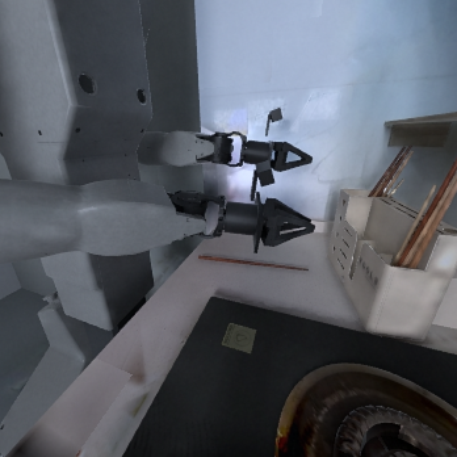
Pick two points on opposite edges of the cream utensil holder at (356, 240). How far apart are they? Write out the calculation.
Real size ~ 20.6 cm
Edges: (358, 317), (409, 205)
Size in the image = sqrt((409 - 358)**2 + (317 - 205)**2) = 123 px
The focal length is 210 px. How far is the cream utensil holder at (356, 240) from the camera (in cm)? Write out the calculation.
Distance = focal length * real size / size in the image = 210 * 20.6 / 123 = 35.2 cm
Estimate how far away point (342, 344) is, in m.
0.30
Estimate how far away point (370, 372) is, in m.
0.26
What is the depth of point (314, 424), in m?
0.21
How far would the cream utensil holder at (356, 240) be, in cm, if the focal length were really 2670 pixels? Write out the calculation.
Distance = focal length * real size / size in the image = 2670 * 20.6 / 123 = 447.2 cm
